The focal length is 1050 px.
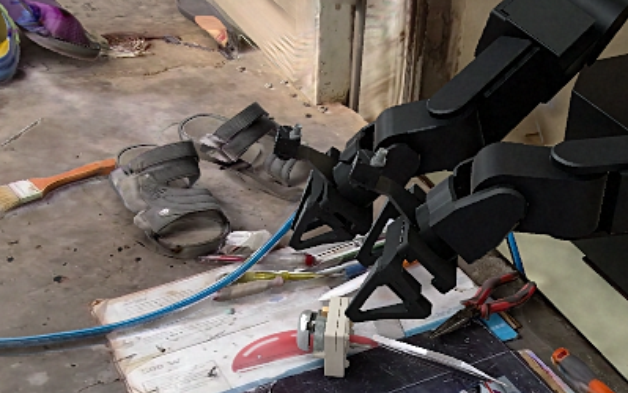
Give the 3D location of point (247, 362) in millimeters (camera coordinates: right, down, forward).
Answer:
(-68, 172, 1085)

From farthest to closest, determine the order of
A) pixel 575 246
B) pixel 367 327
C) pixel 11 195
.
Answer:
pixel 575 246
pixel 11 195
pixel 367 327

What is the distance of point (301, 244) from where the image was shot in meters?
1.189

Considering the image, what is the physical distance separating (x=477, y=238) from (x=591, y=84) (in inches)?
20.92

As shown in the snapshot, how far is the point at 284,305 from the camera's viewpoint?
1.164 metres

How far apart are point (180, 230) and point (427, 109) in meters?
0.351

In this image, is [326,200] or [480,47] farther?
[480,47]

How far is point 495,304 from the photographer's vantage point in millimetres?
1146

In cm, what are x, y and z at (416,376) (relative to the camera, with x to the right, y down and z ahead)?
(10.4, 18.3, 106.8)

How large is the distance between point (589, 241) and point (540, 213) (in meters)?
0.516

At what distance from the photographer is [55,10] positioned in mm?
1636

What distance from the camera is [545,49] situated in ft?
3.729

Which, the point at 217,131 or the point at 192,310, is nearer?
the point at 192,310

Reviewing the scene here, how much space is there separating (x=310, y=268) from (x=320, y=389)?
19.9cm

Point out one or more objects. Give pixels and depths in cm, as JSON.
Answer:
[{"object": "paint brush", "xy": [13, 195], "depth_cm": 133.1}, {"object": "dark grey sandal", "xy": [197, 230], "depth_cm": 125.5}, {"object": "white cardboard sheet", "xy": [230, 338], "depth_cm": 111.6}, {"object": "blue hose", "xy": [285, 228], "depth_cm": 122.5}]

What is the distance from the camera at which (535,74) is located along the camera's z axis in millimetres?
1141

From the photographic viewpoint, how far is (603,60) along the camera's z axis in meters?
1.422

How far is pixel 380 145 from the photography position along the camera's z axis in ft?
3.578
